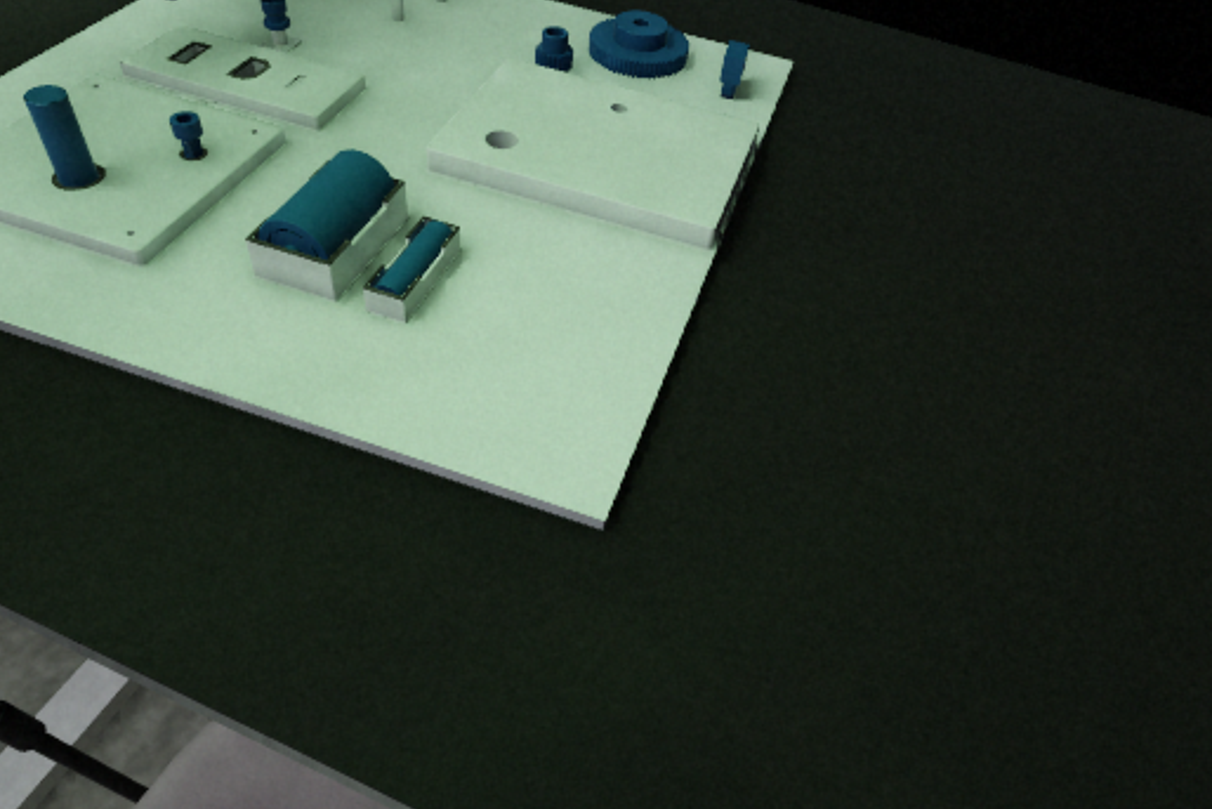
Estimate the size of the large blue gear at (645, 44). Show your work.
Actual size ≈ 6.1 cm
Edge pixels: (589, 38), (688, 49)
Size in pixels = √((688 - 589)² + (49 - 38)²) = 100 px
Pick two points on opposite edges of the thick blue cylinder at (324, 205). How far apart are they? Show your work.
Actual size ≈ 2.9 cm
Edge pixels: (304, 185), (355, 236)
Size in pixels = √((355 - 304)² + (236 - 185)²) = 72 px
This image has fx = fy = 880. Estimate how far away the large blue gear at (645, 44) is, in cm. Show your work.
Depth = focal length × actual size / size in pixels = 880 × 6.1 / 100 = 53.7 cm
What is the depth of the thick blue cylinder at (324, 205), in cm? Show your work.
Depth = focal length × actual size / size in pixels = 880 × 2.9 / 72 = 35.4 cm
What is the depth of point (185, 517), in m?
0.301
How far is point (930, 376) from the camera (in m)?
0.390
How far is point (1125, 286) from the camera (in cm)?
45.2
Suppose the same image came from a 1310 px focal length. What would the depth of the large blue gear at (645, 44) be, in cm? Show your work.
Depth = focal length × actual size / size in pixels = 1310 × 6.1 / 100 = 79.9 cm
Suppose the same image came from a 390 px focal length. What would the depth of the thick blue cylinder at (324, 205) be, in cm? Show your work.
Depth = focal length × actual size / size in pixels = 390 × 2.9 / 72 = 15.7 cm
